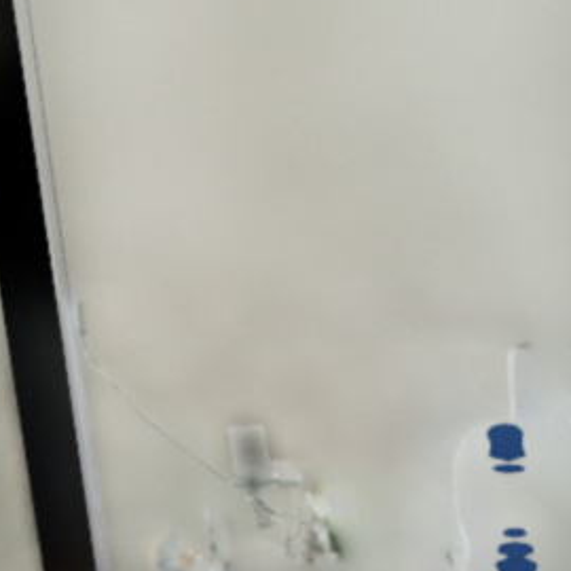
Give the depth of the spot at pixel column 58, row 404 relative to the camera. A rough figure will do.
The distance between the camera and the spot at pixel column 58, row 404 comes out to 2.6 m.

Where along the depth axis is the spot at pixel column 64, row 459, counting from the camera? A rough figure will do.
The camera sees the spot at pixel column 64, row 459 at a depth of 2.6 m.

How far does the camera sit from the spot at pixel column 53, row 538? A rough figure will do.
From the viewpoint of this photo, the spot at pixel column 53, row 538 is 2.7 m away.

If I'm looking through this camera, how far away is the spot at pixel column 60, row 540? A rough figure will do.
The distance between the camera and the spot at pixel column 60, row 540 comes out to 2.7 m.

